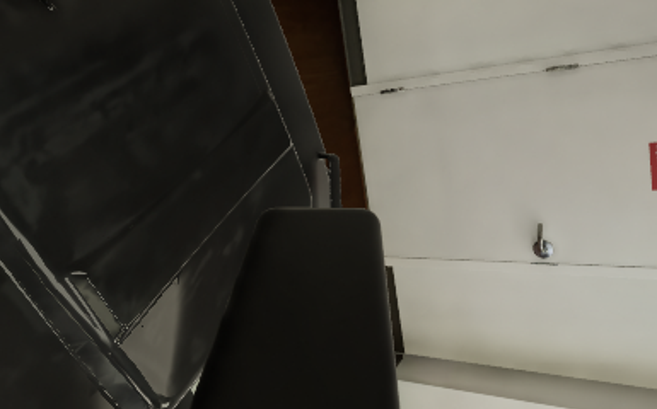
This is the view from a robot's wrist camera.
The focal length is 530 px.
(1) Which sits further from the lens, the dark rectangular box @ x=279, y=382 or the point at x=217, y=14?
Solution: point at x=217, y=14
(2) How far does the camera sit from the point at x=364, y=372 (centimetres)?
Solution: 13.0
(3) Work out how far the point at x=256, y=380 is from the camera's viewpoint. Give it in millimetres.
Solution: 128
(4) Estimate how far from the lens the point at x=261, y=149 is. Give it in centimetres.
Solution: 46.0
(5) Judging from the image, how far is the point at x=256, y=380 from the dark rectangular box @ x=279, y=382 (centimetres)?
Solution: 0.5
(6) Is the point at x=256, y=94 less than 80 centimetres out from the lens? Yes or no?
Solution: yes
